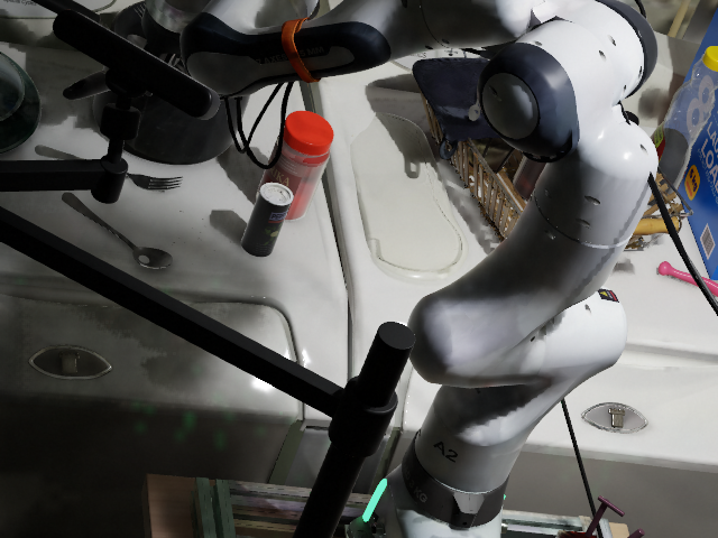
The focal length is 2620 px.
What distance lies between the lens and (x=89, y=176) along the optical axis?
2443mm

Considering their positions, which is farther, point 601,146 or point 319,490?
point 601,146

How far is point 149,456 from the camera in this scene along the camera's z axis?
3123 mm

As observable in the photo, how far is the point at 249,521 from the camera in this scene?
3011 mm

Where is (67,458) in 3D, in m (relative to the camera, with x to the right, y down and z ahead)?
(-0.345, 0.225, 3.099)

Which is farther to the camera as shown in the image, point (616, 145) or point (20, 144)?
point (20, 144)

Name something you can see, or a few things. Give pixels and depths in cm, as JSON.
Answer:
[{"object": "off-white oval panel", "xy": [396, 167], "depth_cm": 337.5}, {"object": "metal spoon", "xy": [70, 200], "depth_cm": 315.7}, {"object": "small dark can", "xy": [263, 238], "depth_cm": 315.7}, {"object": "brown basket", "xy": [495, 182], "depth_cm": 326.1}]

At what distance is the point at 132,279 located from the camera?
7.828 ft

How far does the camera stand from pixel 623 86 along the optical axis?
259.9cm

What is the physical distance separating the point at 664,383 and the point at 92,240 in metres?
0.737

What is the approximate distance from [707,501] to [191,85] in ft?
3.850

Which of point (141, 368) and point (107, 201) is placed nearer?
point (107, 201)

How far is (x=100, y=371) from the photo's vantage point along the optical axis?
3.043 m

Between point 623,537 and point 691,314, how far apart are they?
326 mm

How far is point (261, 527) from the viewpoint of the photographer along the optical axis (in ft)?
9.908

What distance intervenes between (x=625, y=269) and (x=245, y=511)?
658mm

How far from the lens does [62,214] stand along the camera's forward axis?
313.8cm

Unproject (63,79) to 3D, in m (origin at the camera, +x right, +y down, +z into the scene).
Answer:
(-0.376, -0.242, 3.330)
